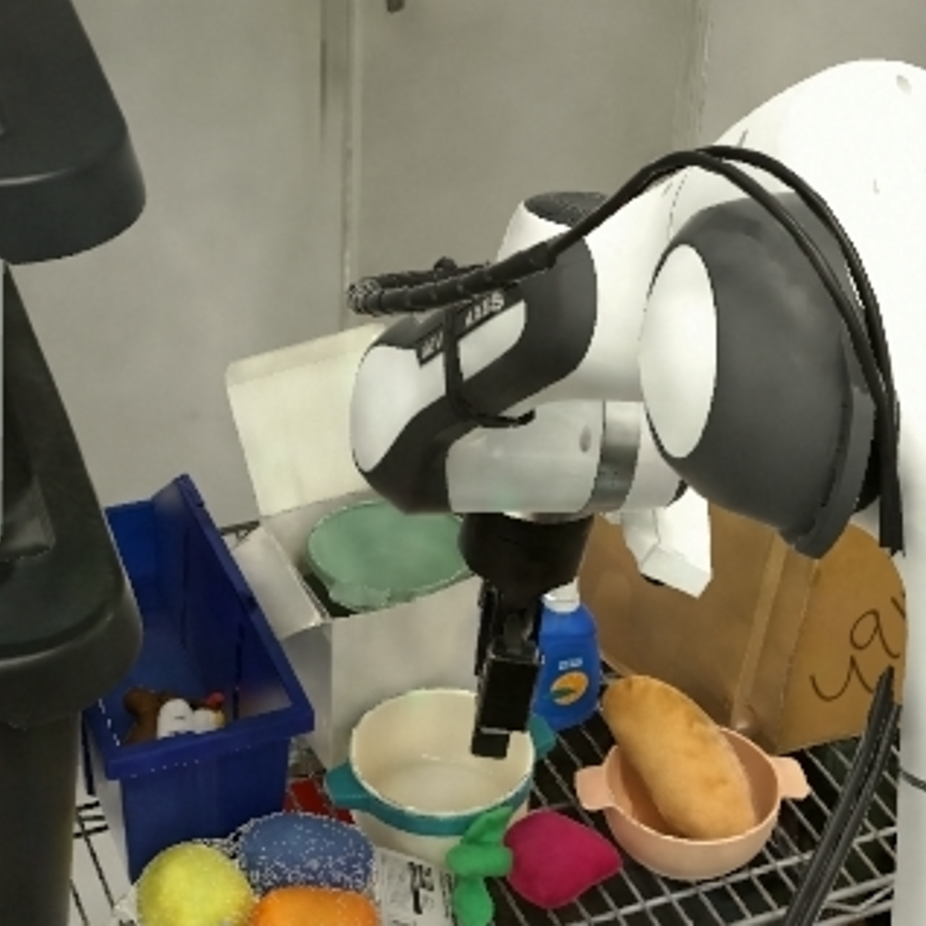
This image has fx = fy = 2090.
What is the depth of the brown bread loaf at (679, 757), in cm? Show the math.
Actual size ≈ 6.1 cm
Edges: (641, 781), (719, 733)
Apparent size = √((719 − 641)² + (781 − 733)²) = 92 px
Depth = focal length × actual size / apparent size = 2090 × 6.1 / 92 = 138.6 cm
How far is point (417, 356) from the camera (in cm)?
98.2
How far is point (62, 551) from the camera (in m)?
1.175
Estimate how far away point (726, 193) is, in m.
0.771
